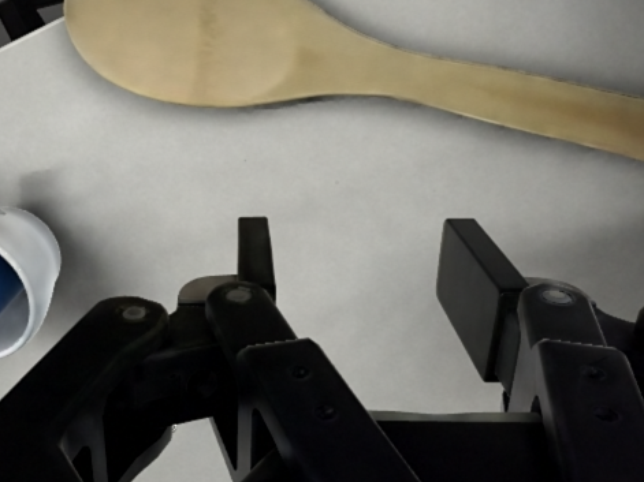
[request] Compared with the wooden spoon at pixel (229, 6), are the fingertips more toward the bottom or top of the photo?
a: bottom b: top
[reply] a: bottom
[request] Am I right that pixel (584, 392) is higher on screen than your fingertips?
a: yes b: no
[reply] b: no
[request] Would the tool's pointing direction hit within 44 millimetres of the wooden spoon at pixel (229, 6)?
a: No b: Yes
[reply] a: No
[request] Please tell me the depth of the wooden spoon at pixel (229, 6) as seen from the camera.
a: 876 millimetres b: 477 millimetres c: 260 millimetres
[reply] c: 260 millimetres
